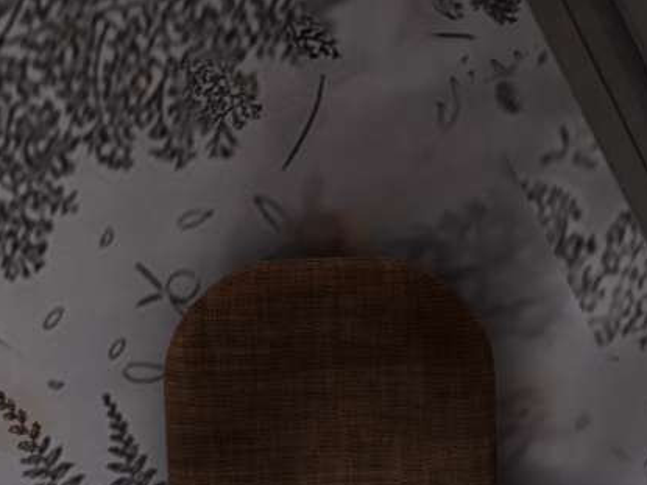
the surface at (237, 209) range from camera: 15 centimetres.
Distance (the surface at (524, 30), the surface at (325, 401)): 9 centimetres.
viewer distance to the surface at (267, 189): 15 centimetres.
the surface at (524, 30) distance to camera: 15 centimetres.
the surface at (325, 401) distance from viewpoint: 12 centimetres.
straight-line distance the surface at (359, 88) to the surface at (267, 189): 3 centimetres.
